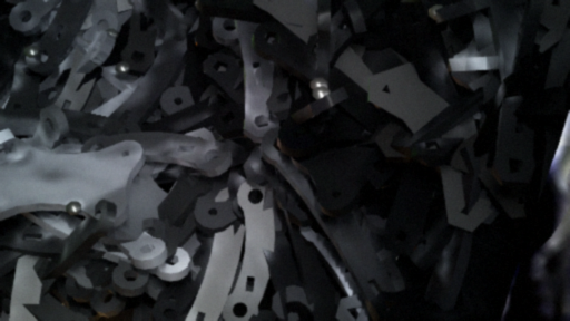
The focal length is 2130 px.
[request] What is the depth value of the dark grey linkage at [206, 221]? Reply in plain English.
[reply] About 563 mm from the camera.
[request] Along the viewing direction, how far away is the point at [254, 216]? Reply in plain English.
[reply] I'd say 559 mm.
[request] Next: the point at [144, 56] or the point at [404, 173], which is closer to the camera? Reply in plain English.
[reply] The point at [404, 173] is closer to the camera.
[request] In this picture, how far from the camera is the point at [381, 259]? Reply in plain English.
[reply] Roughly 541 mm from the viewpoint.
